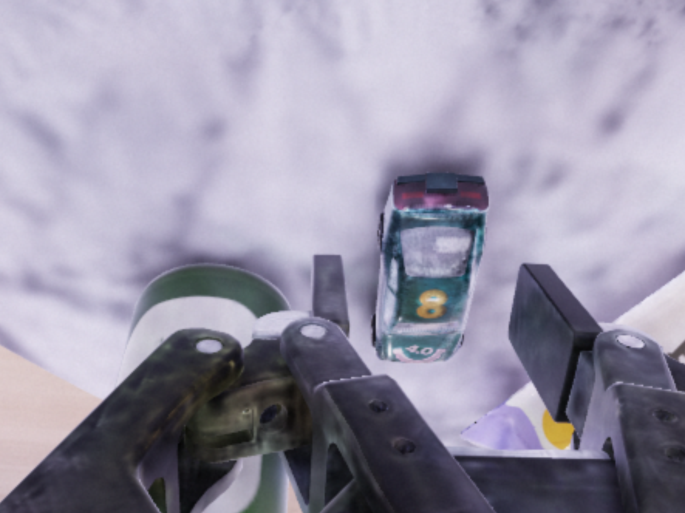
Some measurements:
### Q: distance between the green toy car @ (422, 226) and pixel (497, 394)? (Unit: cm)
10.1 cm

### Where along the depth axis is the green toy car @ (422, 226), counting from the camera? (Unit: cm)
16.8 cm

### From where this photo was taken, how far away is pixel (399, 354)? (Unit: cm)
20.5 cm

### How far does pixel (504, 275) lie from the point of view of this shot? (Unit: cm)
20.0 cm

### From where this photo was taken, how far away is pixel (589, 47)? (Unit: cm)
14.9 cm

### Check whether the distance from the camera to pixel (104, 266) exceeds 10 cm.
yes

